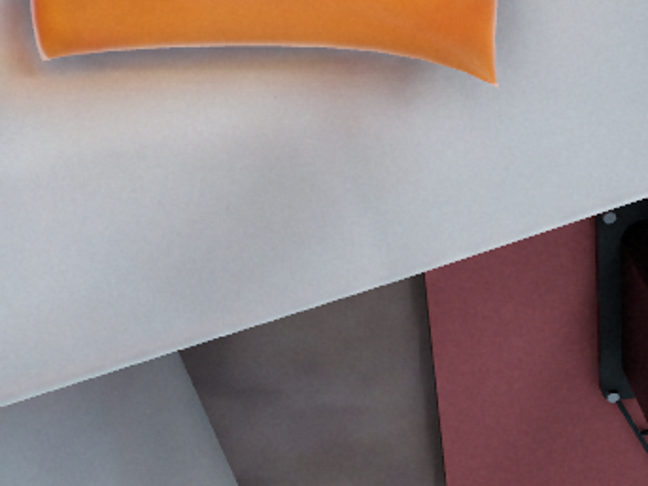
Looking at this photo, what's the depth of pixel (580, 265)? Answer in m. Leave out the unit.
1.060
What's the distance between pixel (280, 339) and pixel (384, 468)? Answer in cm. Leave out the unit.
17.6
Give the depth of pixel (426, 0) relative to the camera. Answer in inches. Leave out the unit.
5.9
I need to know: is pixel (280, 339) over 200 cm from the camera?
no
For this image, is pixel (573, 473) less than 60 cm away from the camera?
no
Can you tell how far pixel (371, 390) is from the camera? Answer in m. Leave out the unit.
1.146
